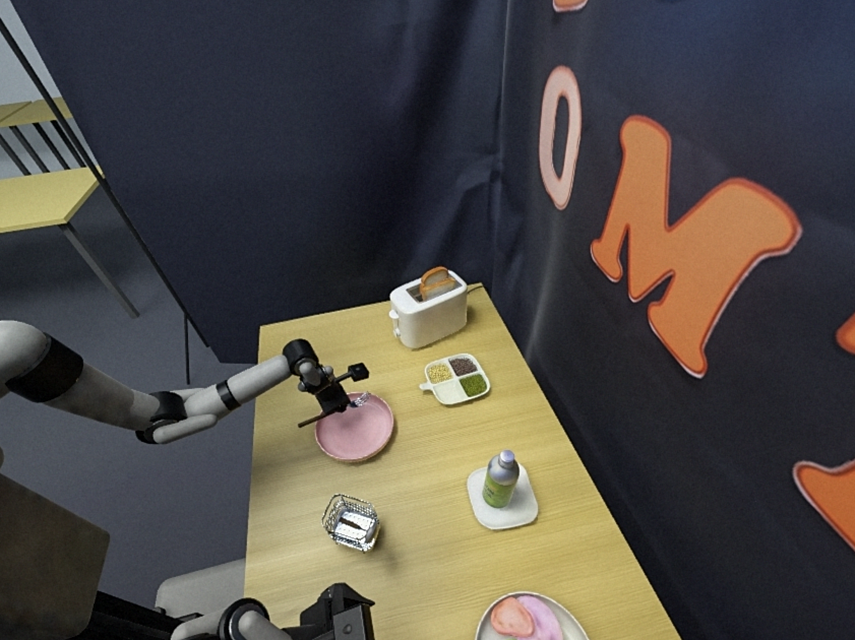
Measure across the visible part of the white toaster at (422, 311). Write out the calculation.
True size: about 23.6 cm
Edge pixels: (393, 323), (467, 294)
Size in the image = sqrt((467 - 393)^2 + (323 - 294)^2) = 79 px
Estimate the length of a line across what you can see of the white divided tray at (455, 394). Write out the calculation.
True size: about 18.6 cm
Edge pixels: (420, 389), (482, 370)
Size in the image = sqrt((482 - 420)^2 + (389 - 370)^2) = 65 px
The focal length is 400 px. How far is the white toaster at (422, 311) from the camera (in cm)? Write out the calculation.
Distance = focal length * true size / size in the image = 400 * 23.6 / 79 = 119.5 cm
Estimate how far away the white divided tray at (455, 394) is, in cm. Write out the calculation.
Distance = focal length * true size / size in the image = 400 * 18.6 / 65 = 114.5 cm
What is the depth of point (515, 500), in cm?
88.4
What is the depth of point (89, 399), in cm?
61.9
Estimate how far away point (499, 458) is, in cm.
76.9
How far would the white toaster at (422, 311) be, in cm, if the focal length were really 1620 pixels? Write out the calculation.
Distance = focal length * true size / size in the image = 1620 * 23.6 / 79 = 483.9 cm
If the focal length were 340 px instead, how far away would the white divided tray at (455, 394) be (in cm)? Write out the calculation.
Distance = focal length * true size / size in the image = 340 * 18.6 / 65 = 97.3 cm
